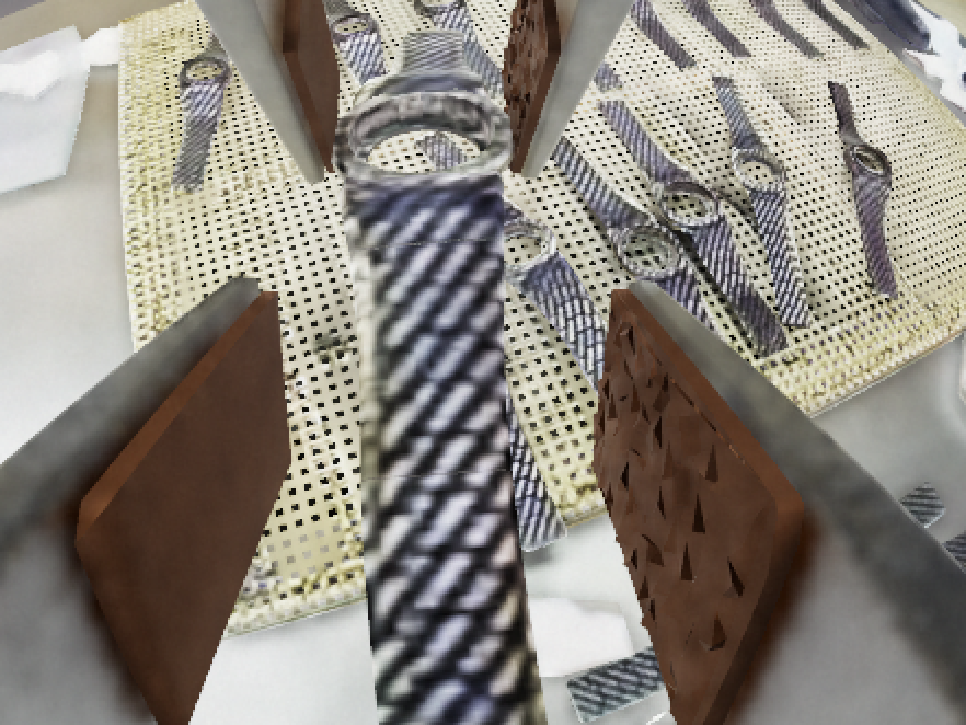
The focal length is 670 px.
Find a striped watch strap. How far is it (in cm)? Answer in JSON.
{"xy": [423, 312], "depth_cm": 9.9}
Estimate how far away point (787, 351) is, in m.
0.301
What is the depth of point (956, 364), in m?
0.305
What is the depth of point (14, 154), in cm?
41.1
